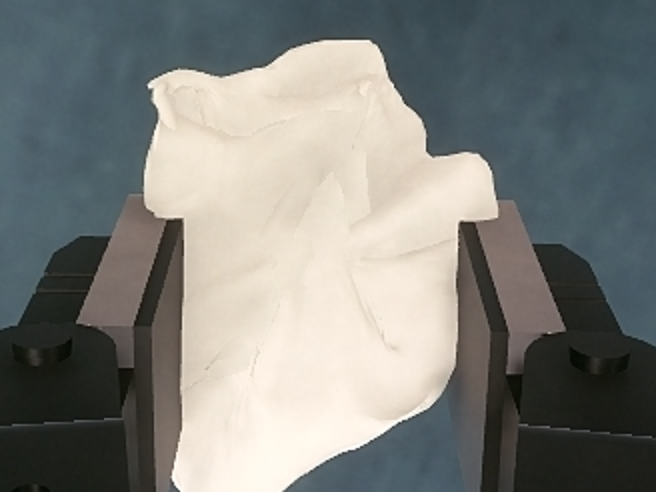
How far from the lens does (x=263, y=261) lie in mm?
149

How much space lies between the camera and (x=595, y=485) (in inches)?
3.51

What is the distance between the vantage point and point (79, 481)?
8.8 centimetres

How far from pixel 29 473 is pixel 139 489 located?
0.04 meters

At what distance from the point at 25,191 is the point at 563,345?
0.12 m

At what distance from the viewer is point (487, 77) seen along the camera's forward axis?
0.21m

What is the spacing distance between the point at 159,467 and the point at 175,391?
0.01 m

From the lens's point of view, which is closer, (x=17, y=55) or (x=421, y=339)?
(x=421, y=339)

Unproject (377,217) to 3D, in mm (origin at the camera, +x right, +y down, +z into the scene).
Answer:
(5, -3, 150)

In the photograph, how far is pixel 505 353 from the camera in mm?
124

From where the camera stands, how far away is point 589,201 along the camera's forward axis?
21.7 centimetres

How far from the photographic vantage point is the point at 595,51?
0.684 feet

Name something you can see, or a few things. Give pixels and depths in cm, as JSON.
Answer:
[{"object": "paper scrap", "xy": [265, 199], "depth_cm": 14.9}]

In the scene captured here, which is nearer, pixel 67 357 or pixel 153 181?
pixel 67 357

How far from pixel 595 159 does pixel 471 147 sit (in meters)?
0.02

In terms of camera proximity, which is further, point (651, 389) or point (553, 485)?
point (651, 389)

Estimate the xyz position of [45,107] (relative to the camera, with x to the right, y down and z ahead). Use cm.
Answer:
(-4.2, -2.0, 21.0)

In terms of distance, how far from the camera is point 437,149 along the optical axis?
0.701ft
